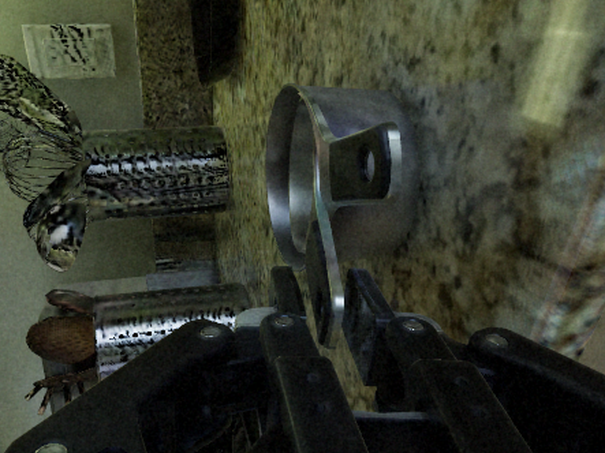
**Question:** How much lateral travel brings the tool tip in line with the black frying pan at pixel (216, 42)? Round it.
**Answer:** 4 cm to the left

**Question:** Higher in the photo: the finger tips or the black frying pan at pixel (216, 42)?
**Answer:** the black frying pan at pixel (216, 42)

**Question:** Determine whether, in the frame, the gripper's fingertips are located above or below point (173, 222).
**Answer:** below

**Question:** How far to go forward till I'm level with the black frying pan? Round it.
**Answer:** 41 cm

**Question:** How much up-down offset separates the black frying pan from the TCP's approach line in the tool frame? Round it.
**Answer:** 9 cm up

